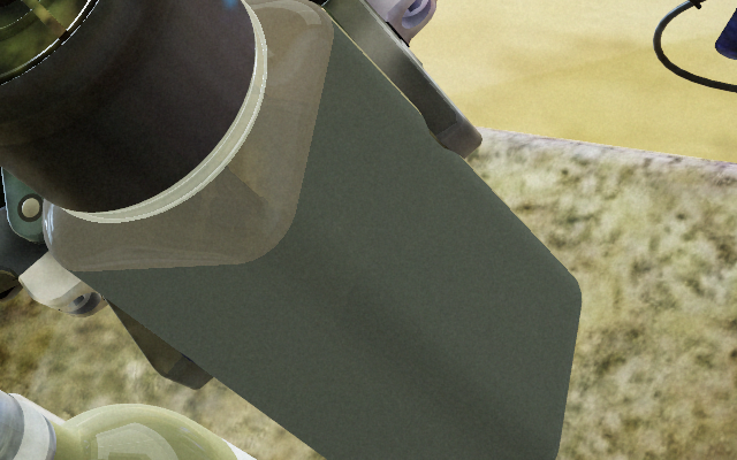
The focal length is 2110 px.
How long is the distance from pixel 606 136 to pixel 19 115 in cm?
173.6

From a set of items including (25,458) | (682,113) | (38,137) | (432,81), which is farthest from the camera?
(682,113)

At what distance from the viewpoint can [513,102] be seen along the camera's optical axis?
6.908 ft

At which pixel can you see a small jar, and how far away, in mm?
(347,188), 372 mm

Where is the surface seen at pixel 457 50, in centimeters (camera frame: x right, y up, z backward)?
(9.2, 18.5, -216.9)

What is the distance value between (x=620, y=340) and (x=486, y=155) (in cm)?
11.7

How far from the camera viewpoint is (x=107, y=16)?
31.8 centimetres

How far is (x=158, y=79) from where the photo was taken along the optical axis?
33.2 cm

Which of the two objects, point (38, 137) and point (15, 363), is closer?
point (38, 137)

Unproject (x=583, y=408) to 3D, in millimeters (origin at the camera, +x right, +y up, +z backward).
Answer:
(86, -72, -846)

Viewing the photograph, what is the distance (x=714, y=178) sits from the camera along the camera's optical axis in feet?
2.83

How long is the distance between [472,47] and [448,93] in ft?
0.18

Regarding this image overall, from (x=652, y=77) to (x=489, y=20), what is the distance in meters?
0.21

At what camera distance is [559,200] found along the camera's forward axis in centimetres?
89.4

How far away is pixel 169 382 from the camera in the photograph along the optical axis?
956 millimetres

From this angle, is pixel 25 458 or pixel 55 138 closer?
pixel 55 138

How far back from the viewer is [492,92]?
6.968ft

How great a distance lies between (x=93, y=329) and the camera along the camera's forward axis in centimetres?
99.2
